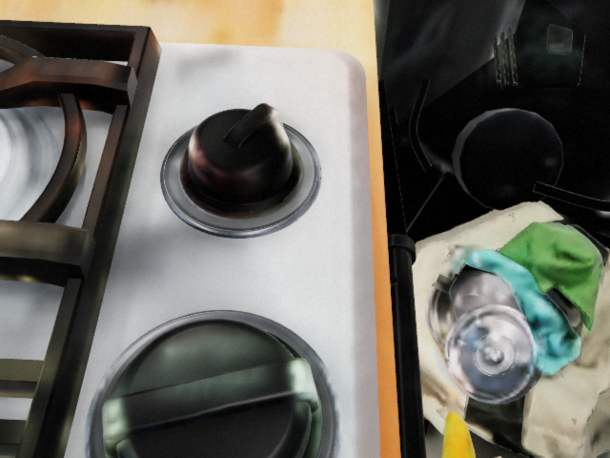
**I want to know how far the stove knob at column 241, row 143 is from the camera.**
About 20.2cm.

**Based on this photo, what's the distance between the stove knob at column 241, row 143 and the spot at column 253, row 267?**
Roughly 3.7cm.

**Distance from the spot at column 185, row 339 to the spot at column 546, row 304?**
I get 58.2cm.

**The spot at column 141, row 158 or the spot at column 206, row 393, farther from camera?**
The more distant is the spot at column 141, row 158.

